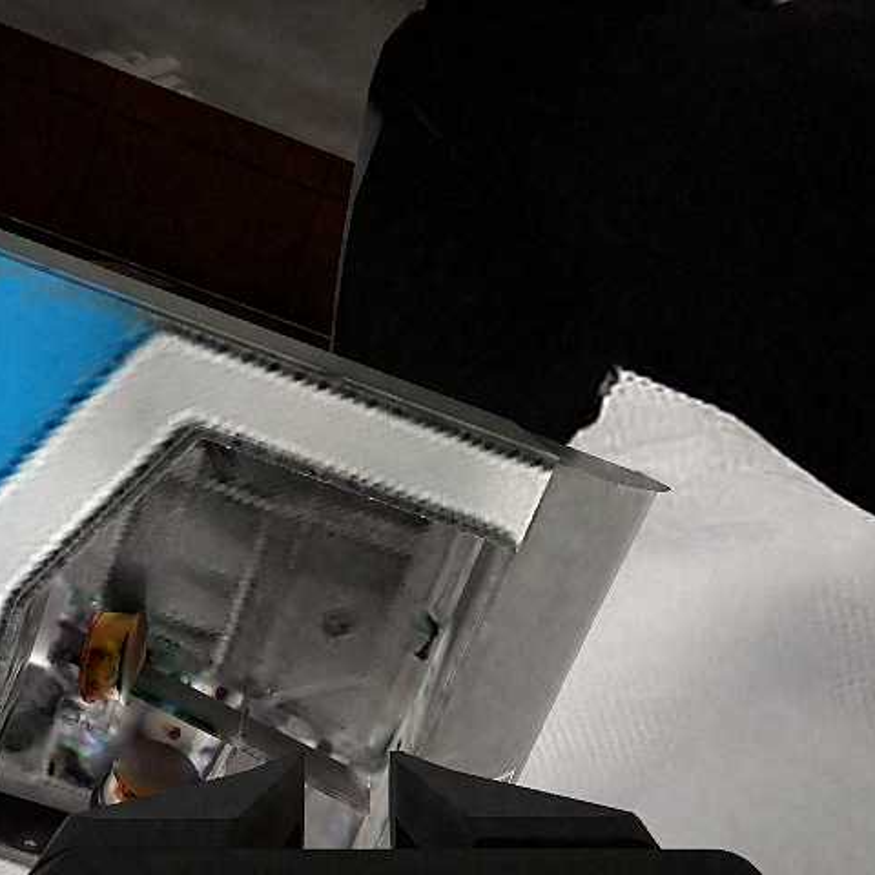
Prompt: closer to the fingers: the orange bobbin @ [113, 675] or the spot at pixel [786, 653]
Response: The orange bobbin @ [113, 675].

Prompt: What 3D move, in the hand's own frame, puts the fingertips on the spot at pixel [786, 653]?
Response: Right: 18.2 centimeters, then down: 2.6 centimeters, then forward: 15.0 centimeters.

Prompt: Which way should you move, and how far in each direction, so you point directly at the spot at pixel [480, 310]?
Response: Right: 4.9 centimeters, then up: 11.0 centimeters.

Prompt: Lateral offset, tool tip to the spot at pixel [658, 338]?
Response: Right: 11.0 centimeters.

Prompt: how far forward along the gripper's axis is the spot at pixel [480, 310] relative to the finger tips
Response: 11.8 centimeters.

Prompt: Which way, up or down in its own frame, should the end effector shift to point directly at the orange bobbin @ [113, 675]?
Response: Up.

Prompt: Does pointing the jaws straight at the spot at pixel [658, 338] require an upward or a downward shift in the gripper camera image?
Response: Up.

